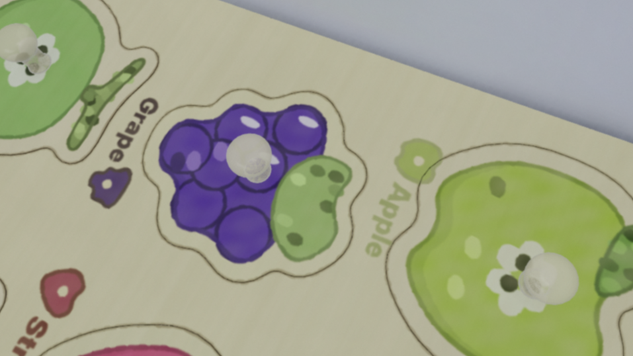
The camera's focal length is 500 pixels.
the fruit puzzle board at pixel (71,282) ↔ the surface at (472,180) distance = 10.4 cm
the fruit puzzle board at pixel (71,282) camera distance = 12.5 cm
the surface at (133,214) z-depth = 12.9 cm
